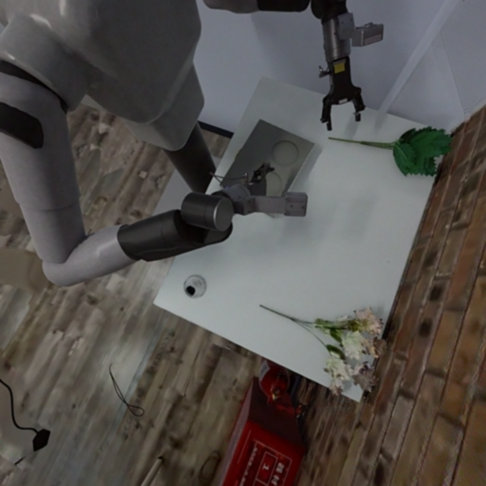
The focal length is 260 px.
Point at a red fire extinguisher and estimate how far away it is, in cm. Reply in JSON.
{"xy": [269, 372], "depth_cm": 104.7}
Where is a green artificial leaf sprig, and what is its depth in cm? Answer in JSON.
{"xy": [422, 142], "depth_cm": 67.1}
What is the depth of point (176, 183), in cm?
134.1
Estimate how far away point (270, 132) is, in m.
0.755
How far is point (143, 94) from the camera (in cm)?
42.6
